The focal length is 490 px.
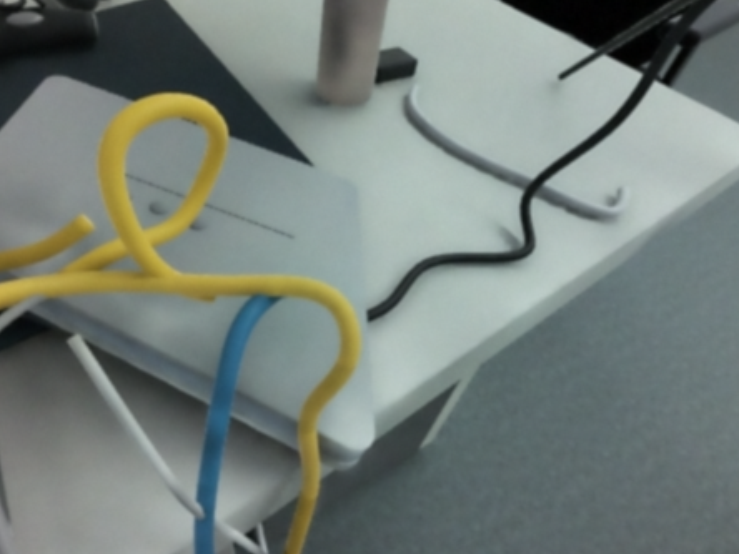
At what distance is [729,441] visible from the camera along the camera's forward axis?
117.1cm

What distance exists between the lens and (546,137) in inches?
16.35

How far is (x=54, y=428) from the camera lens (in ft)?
0.61

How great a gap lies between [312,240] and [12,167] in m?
0.15

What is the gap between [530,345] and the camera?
4.136ft

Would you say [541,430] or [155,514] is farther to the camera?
[541,430]

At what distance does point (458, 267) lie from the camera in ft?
0.97

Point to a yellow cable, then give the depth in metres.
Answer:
[77,283], 0.137 metres

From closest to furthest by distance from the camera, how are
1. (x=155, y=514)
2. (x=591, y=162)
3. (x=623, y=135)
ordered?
(x=155, y=514), (x=591, y=162), (x=623, y=135)

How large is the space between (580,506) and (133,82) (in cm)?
105.5

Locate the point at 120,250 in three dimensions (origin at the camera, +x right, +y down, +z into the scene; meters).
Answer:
(-0.085, -0.009, 0.155)

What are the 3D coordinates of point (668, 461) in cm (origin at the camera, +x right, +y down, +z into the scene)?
(61.9, 39.7, 110.6)

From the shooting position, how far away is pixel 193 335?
0.624 feet

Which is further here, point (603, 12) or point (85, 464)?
point (603, 12)

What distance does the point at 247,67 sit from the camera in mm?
425

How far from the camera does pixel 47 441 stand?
7.15 inches

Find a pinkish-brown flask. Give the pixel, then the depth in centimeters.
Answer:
(360, 12), 35.0 centimeters

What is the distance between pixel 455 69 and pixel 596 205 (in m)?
0.21

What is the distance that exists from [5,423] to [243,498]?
4.16 inches
